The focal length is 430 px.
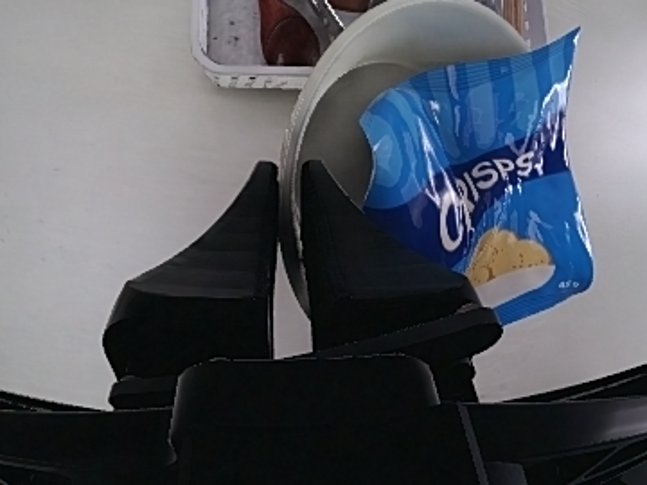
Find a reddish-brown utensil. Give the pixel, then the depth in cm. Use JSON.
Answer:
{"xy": [286, 36], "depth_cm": 24.8}

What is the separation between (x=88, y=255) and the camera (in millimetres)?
250

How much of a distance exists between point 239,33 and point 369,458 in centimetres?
27.4

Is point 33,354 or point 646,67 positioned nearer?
point 33,354

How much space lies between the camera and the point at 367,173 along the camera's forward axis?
6.81 inches

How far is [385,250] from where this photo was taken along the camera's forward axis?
0.08m

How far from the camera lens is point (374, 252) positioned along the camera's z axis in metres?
0.07

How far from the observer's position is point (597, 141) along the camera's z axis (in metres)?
0.38

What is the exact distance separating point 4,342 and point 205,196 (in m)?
0.18

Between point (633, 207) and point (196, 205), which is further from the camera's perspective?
point (633, 207)

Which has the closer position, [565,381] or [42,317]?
[42,317]

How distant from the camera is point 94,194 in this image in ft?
0.80

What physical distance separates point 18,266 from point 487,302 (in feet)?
0.90

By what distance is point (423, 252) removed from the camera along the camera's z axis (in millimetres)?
131

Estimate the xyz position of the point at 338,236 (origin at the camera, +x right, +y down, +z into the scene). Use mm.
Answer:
(3, -1, 81)

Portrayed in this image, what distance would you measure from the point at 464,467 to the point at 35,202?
28.5cm

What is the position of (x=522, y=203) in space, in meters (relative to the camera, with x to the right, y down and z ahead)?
(0.070, -0.011, 0.139)

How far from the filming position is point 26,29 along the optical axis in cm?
20.5
